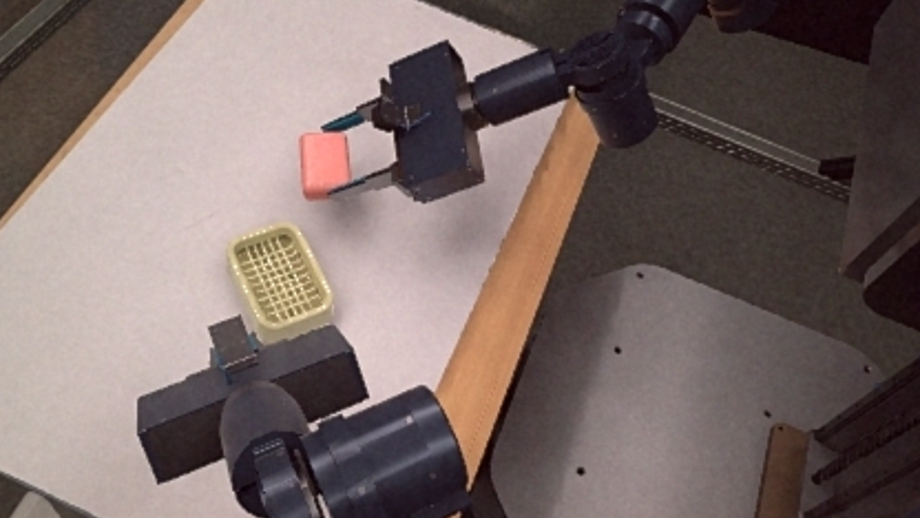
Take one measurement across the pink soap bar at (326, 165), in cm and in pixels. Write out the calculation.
Physical size ≈ 5.3 cm
Edge pixels: (301, 167), (349, 165)
Size in pixels = √((349 - 301)² + (167 - 165)²) = 48 px
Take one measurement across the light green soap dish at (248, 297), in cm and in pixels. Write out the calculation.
Physical size ≈ 9.0 cm
Edge pixels: (241, 299), (318, 263)
Size in pixels = √((318 - 241)² + (299 - 263)²) = 85 px
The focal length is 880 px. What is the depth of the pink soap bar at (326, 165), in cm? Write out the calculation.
Distance = focal length · physical size / size in pixels = 880 · 5.3 / 48 = 97.2 cm
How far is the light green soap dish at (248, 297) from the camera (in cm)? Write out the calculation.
Distance = focal length · physical size / size in pixels = 880 · 9.0 / 85 = 93.2 cm
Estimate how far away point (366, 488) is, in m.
0.468
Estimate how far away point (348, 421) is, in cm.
49.6
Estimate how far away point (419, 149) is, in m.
0.904
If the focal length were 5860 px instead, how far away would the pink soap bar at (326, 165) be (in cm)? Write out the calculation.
Distance = focal length · physical size / size in pixels = 5860 · 5.3 / 48 = 647.0 cm
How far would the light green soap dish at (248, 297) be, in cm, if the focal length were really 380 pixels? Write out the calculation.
Distance = focal length · physical size / size in pixels = 380 · 9.0 / 85 = 40.2 cm
